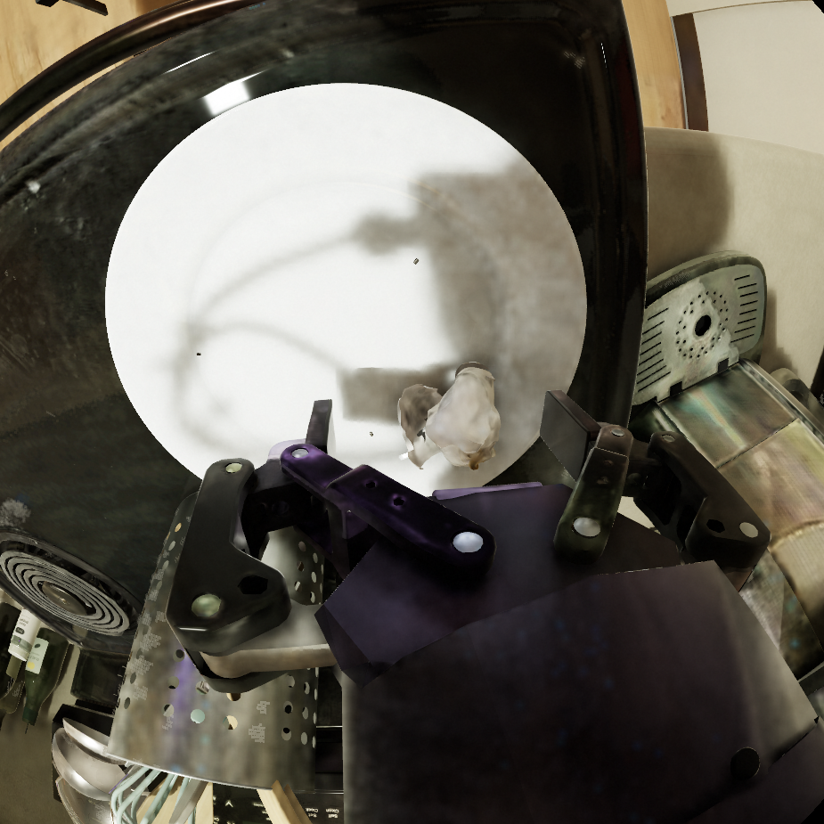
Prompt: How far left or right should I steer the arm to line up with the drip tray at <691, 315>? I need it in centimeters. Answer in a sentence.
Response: Relative to the jaws, the side-to-side position of the drip tray at <691, 315> is 20.0 cm to the right.

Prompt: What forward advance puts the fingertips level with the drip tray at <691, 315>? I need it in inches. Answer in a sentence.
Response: The axial distance from the jaws to the drip tray at <691, 315> is 2.5 in.

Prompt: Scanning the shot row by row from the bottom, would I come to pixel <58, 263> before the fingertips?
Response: No.

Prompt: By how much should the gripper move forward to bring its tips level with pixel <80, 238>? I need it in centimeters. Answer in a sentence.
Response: The approach-axis offset between the TCP and pixel <80, 238> is 3.4 cm.

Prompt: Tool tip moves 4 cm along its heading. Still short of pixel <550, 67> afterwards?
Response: No

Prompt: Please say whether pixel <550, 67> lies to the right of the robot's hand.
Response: Yes

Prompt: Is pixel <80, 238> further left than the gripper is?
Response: Yes

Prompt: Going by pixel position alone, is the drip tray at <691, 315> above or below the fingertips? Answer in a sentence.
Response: In the picture, the drip tray at <691, 315> is above the fingertips.

